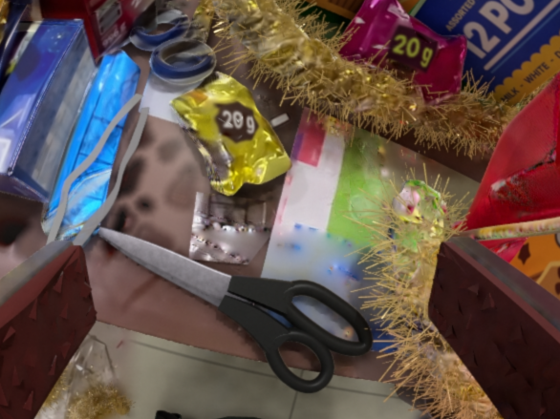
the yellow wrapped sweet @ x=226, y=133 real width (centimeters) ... 4.5
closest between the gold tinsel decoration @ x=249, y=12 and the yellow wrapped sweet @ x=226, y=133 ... gold tinsel decoration
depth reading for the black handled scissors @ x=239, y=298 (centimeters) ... 22.0
